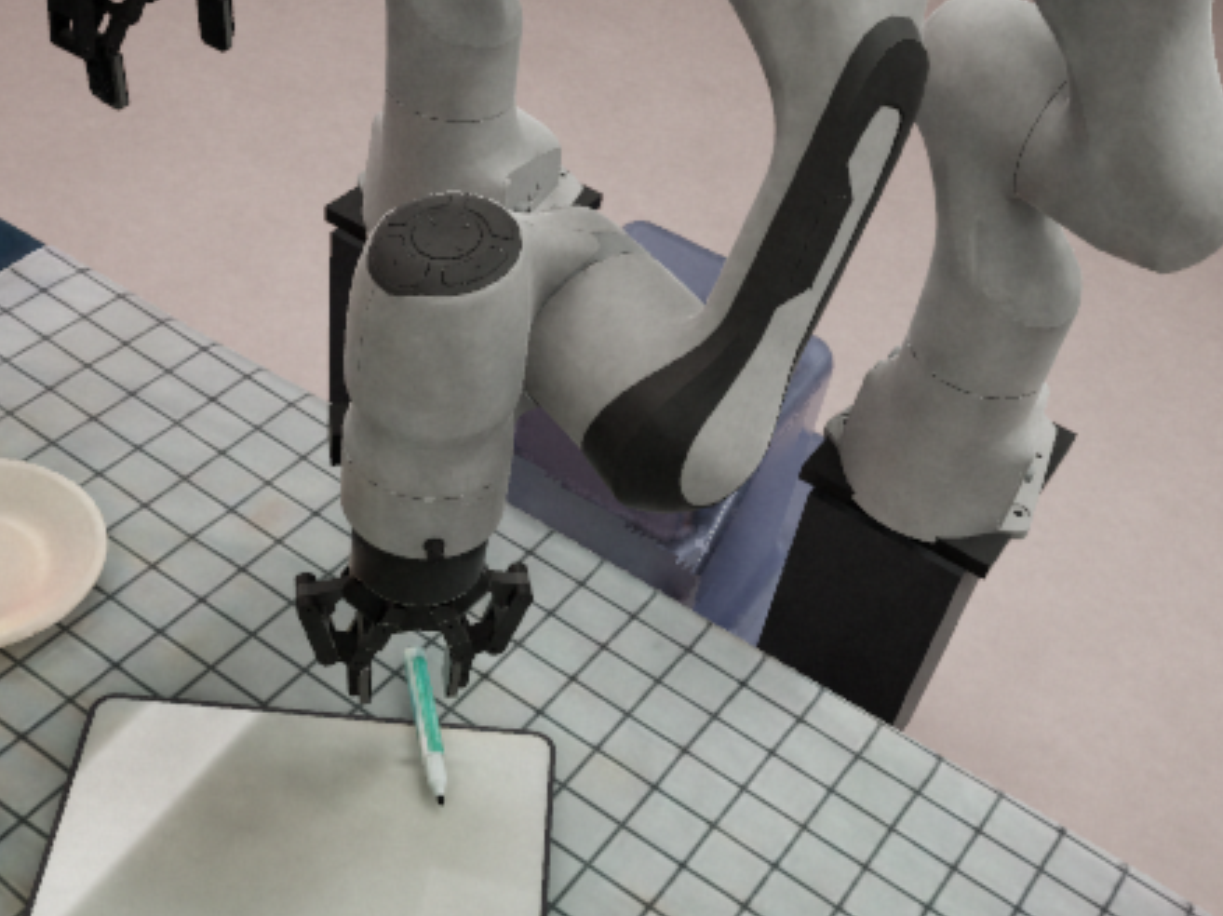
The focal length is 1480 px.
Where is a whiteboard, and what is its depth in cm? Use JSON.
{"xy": [249, 822], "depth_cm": 90.3}
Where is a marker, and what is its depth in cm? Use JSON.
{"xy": [425, 707], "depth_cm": 96.4}
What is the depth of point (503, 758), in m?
0.966
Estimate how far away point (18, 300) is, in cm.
120.2
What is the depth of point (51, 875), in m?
0.858
